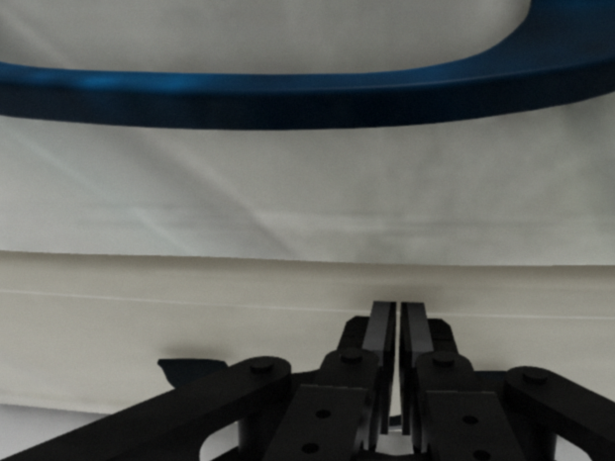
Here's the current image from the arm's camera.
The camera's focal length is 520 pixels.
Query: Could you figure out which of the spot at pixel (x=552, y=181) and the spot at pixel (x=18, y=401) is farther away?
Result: spot at pixel (x=18, y=401)
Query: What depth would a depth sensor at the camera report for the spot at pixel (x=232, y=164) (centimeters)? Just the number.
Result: 11.1
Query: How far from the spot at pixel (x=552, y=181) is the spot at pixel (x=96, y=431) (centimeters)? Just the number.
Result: 9.6
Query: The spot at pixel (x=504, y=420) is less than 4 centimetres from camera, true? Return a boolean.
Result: False
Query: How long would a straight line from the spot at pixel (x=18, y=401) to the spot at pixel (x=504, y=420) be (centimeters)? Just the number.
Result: 28.5
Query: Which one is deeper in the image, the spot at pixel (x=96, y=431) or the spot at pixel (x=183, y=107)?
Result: spot at pixel (x=96, y=431)
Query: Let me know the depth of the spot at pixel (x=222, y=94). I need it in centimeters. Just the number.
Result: 6.4
